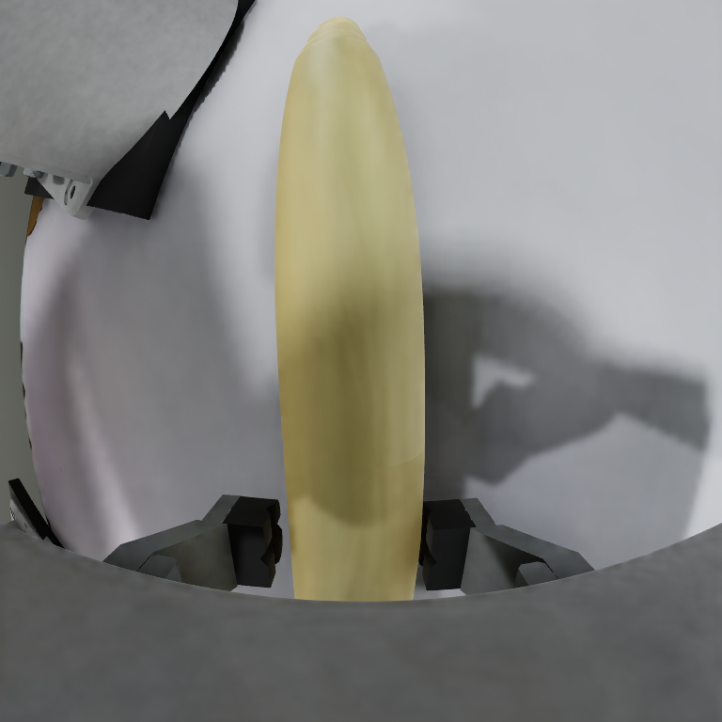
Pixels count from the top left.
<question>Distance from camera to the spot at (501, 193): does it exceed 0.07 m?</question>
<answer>yes</answer>
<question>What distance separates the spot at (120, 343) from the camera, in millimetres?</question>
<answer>Around 155 mm.</answer>
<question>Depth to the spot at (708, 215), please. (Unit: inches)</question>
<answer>I'd estimate 2.7 in.</answer>
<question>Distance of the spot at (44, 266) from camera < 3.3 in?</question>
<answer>no</answer>
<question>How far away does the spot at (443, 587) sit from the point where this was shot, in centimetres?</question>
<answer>I'd say 7.1 cm.</answer>
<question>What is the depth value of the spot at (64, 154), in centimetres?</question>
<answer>Depth: 10.7 cm.</answer>
